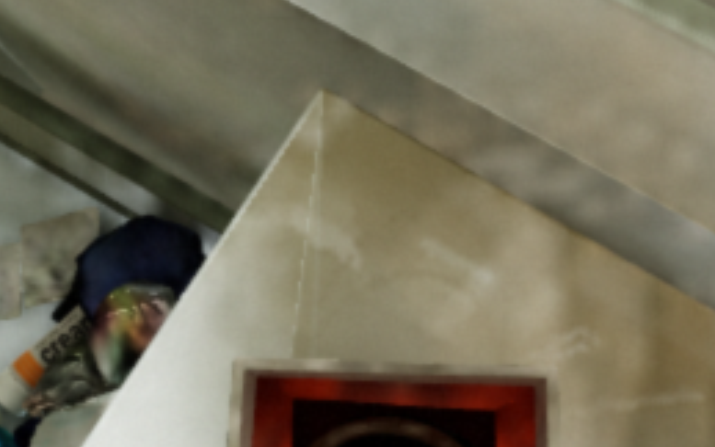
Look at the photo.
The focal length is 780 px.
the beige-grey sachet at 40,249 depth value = 54.7 centimetres
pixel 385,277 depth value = 26.6 centimetres
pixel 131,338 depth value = 47.3 centimetres
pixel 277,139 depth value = 39.1 centimetres
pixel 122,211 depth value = 55.2 centimetres
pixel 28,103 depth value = 50.6 centimetres
